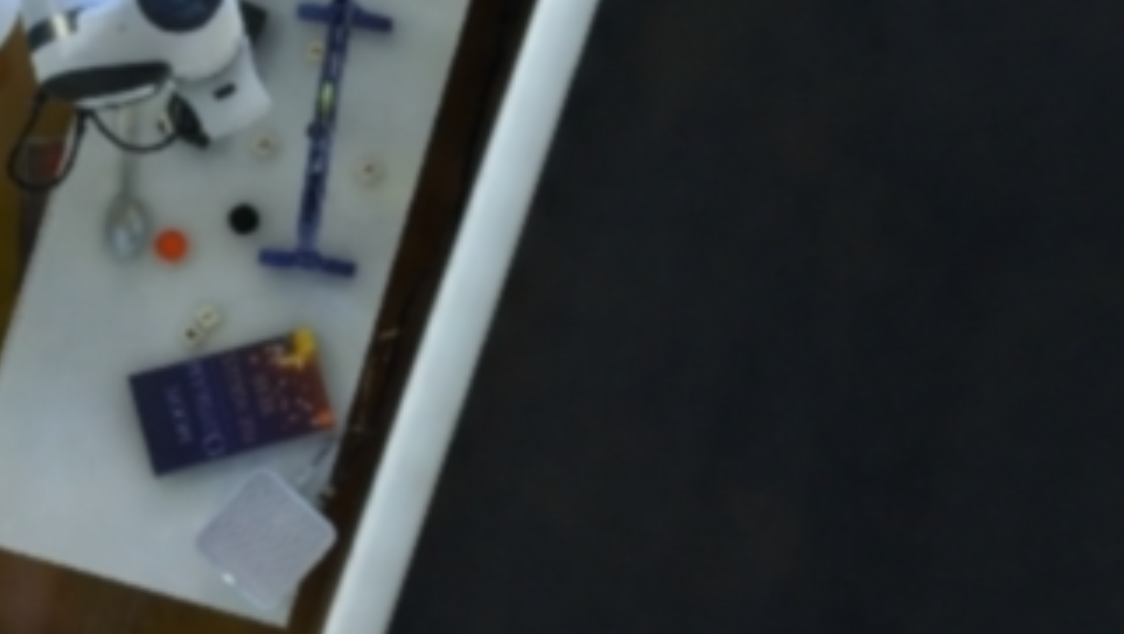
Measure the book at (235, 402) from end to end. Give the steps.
Physical size ≈ 19.0 cm
Edges: (140, 428), (321, 379)
Size in the image = √((321 - 140)² + (428 - 379)²) = 188 px
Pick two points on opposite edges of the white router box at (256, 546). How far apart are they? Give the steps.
Physical size ≈ 10.6 cm
Edges: (227, 580), (300, 498)
Size in the image = √((300 - 227)² + (580 - 498)²) = 110 px
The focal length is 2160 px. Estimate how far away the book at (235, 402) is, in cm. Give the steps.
Distance = focal length · physical size / size in the image = 2160 · 19.0 / 188 = 218.3 cm
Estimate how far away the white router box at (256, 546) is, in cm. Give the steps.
Distance = focal length · physical size / size in the image = 2160 · 10.6 / 110 = 208.1 cm
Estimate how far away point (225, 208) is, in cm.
224.6
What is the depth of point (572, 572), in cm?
286.5
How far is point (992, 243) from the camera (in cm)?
295.1
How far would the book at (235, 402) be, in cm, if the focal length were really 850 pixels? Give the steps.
Distance = focal length · physical size / size in the image = 850 · 19.0 / 188 = 85.9 cm
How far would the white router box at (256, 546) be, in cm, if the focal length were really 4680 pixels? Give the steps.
Distance = focal length · physical size / size in the image = 4680 · 10.6 / 110 = 451.0 cm
